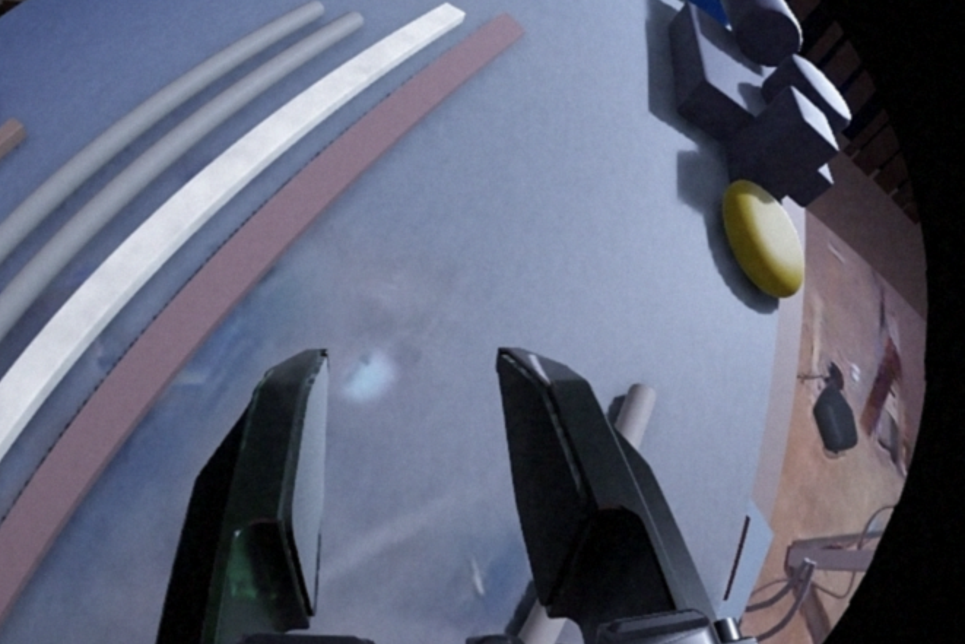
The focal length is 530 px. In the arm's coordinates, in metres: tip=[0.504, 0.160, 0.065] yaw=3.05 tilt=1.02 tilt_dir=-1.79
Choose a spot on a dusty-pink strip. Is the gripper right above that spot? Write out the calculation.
Dusty-pink strip: at (332, 174)
Going straight down, the gripper lands at: (339, 468)
Offset right in the image ≈ -0.013 m
Offset up in the image ≈ 0.151 m
Image right, in the arm's axes = (cos(yaw), sin(yaw)) = (cos(3.05), sin(3.05)) = (-0.996, 0.091)
Image up, in the arm's axes = (-sin(yaw), cos(yaw)) = (-0.091, -0.996)
Move = offset right * image right + offset up * image up = -0.013 * (-0.996, 0.091) + 0.151 * (-0.091, -0.996) = (-0.001, -0.152) m
Target = tip + move = (0.504, 0.160) + (-0.001, -0.152) = (0.503, 0.008) m
Distance to move = sqrt((-0.001)^2 + (-0.152)^2) = 0.152 m
Lined up (within 0.02 m)? 0.152 >= 0.02, so no
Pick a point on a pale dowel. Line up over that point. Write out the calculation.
Pale dowel: at (133, 177)
Going straight down, the gripper lands at: (339, 468)
Offset right in the image ≈ -0.114 m
Offset up in the image ≈ 0.132 m
Image right, in the arm's axes = (cos(yaw), sin(yaw)) = (cos(3.05), sin(3.05)) = (-0.996, 0.091)
Image up, in the arm's axes = (-sin(yaw), cos(yaw)) = (-0.091, -0.996)
Move = offset right * image right + offset up * image up = -0.114 * (-0.996, 0.091) + 0.132 * (-0.091, -0.996) = (0.102, -0.142) m
Target = tip + move = (0.504, 0.160) + (0.102, -0.142) = (0.606, 0.018) m
Distance to move = sqrt(0.102^2 + (-0.142)^2) = 0.175 m
Lined up before the move (within 0.02 m)? 0.175 >= 0.02, so no
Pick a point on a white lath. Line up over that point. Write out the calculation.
White lath: at (86, 323)
Going straight down, the gripper lands at: (339, 468)
Offset right in the image ≈ -0.116 m
Offset up in the image ≈ 0.052 m
Image right, in the arm's axes = (cos(yaw), sin(yaw)) = (cos(3.05), sin(3.05)) = (-0.996, 0.091)
Image up, in the arm's axes = (-sin(yaw), cos(yaw)) = (-0.091, -0.996)
Move = offset right * image right + offset up * image up = -0.116 * (-0.996, 0.091) + 0.052 * (-0.091, -0.996) = (0.111, -0.062) m
Target = tip + move = (0.504, 0.160) + (0.111, -0.062) = (0.615, 0.098) m
Distance to move = sqrt(0.111^2 + (-0.062)^2) = 0.127 m
Lined up before the move (within 0.02 m)? 0.127 >= 0.02, so no
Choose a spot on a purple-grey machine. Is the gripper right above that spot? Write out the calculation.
Purple-grey machine: at (797, 123)
Going straight down, the gripper lands at: (339, 468)
Offset right in the image ≈ 0.323 m
Offset up in the image ≈ 0.255 m
Image right, in the arm's axes = (cos(yaw), sin(yaw)) = (cos(3.05), sin(3.05)) = (-0.996, 0.091)
Image up, in the arm's axes = (-sin(yaw), cos(yaw)) = (-0.091, -0.996)
Move = offset right * image right + offset up * image up = 0.323 * (-0.996, 0.091) + 0.255 * (-0.091, -0.996) = (-0.345, -0.225) m
Target = tip + move = (0.504, 0.160) + (-0.345, -0.225) = (0.159, -0.065) m
Distance to move = sqrt((-0.345)^2 + (-0.225)^2) = 0.412 m
Lined up (within 0.02 m)? 0.412 >= 0.02, so no
